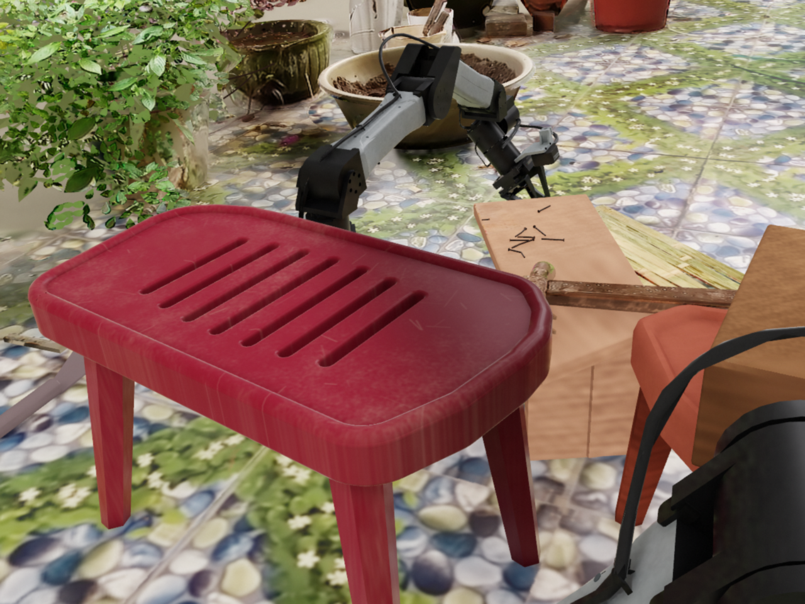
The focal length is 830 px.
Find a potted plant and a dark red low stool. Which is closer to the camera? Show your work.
Potted plant: pixel (109, 133), depth ~ 176.4 cm
Dark red low stool: pixel (455, 341), depth ~ 70.2 cm
Depths: 70.2 < 176.4
Closer to the camera: dark red low stool
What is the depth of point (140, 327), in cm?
75.9
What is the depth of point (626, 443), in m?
1.02
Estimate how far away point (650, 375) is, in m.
0.76
